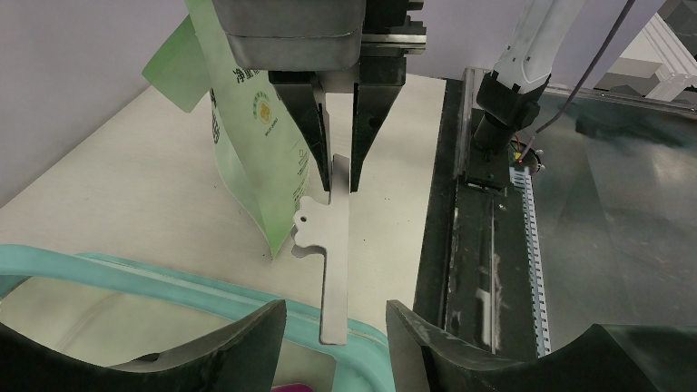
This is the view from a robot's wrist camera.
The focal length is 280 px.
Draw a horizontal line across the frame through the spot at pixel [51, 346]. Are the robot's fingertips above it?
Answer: Yes
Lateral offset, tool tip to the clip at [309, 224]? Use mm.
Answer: Left: 21 millimetres
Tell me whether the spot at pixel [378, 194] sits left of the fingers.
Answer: No
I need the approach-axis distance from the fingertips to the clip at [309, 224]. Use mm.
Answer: 72 millimetres
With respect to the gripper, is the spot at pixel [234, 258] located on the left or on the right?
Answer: Left
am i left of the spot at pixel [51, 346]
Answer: No
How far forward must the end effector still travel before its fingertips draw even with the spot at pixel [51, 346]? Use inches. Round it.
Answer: 4 inches
